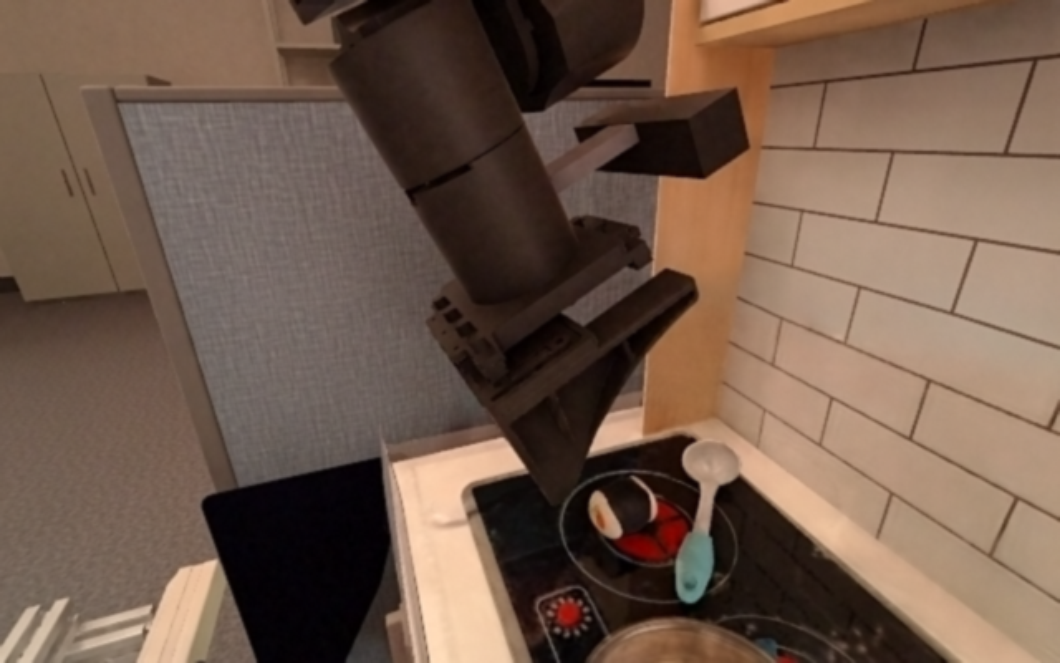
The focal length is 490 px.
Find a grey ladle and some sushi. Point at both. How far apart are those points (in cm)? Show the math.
Grey ladle: at (699, 463), depth: about 35.6 cm
Sushi: at (626, 512), depth: about 28.5 cm
Offset in the image plane: about 6.8 cm
Depth offset = 35.6 - 28.5 = 7.1 cm
Straight-line distance = sqrt(offset in the image plane^2 + depth offset^2) = sqrt(6.8^2 + 7.1^2) = 9.8 cm
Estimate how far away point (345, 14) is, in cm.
16.3
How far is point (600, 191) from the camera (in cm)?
44.6
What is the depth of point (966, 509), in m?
0.25
